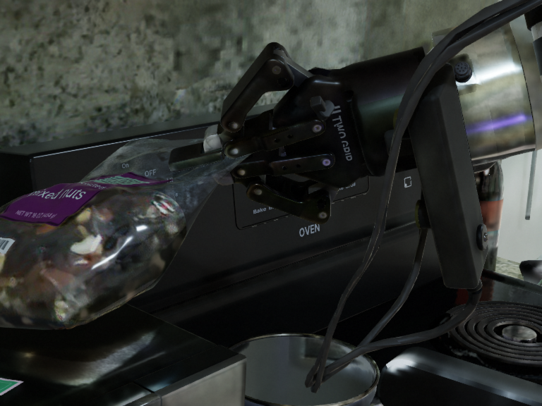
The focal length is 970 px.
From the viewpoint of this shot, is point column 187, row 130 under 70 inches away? Yes
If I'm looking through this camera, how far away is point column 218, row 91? Roughly 45.0 inches.
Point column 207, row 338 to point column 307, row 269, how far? Just about 7.0 inches.
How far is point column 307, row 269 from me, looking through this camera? Approximately 46.9 inches.
